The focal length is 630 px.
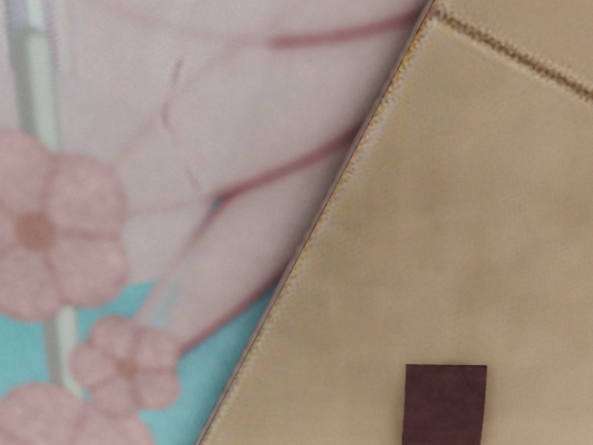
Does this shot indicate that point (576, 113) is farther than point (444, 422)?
No

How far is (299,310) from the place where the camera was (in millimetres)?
180

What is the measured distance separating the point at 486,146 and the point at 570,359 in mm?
70

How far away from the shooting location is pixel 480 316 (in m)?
0.179

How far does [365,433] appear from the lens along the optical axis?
0.190m

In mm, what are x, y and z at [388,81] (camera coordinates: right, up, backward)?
(25, 37, -168)

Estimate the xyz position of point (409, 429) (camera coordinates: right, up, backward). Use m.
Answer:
(0.034, -0.063, -0.186)

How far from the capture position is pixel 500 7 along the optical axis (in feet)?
0.516

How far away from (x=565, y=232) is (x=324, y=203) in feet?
0.220

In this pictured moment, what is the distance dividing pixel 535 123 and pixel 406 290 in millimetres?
56

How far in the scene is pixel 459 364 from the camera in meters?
0.183

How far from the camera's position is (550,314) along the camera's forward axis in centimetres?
17.8

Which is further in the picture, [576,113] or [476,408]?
[476,408]

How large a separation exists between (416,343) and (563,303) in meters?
0.043

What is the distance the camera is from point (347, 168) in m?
0.169

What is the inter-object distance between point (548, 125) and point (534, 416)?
0.287 feet

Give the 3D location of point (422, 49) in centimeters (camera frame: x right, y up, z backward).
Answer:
(3.2, 4.4, -16.0)

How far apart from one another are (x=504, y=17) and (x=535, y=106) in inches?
0.93

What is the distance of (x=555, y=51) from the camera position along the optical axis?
159mm

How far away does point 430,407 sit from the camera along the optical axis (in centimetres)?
18.4
